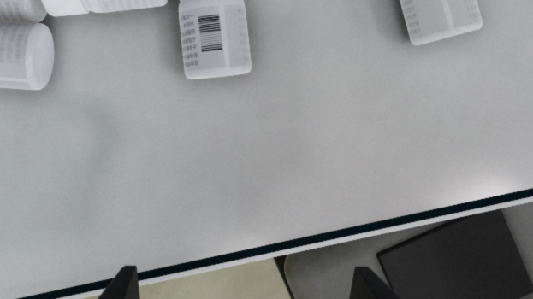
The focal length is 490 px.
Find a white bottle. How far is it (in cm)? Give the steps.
Position in the image: (217, 29)
Opposite edges: (181, 36), (247, 29)
Span in pixels = √((247 - 181)² + (36 - 29)²) = 66 px
Actual span ≈ 2.9 cm
Distance from the camera = focal length · actual span / span in pixels = 490 · 2.9 / 66 = 21.5 cm
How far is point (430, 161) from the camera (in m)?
0.24
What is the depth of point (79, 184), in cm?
23.7
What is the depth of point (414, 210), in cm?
23.9
